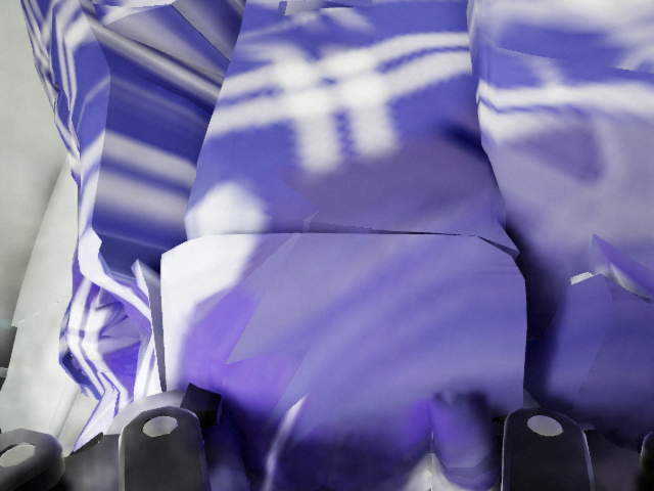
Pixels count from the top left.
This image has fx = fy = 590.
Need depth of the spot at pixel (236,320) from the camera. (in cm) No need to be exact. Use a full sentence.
The estimated depth of the spot at pixel (236,320) from the camera is 10 centimetres.
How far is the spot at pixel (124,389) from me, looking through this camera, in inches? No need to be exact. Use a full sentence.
Along the camera's viewing axis, the spot at pixel (124,389) is 7 inches out.
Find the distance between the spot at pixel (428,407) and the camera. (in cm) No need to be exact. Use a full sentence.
Along the camera's viewing axis, the spot at pixel (428,407) is 9 centimetres out.
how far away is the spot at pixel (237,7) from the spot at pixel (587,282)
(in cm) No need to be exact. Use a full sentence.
Taking depth into account, the spot at pixel (587,282) and the spot at pixel (237,7) are 11 centimetres apart.
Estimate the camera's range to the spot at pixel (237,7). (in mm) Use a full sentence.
From the lens, the spot at pixel (237,7) is about 160 millimetres away.
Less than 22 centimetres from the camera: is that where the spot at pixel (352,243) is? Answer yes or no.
Yes
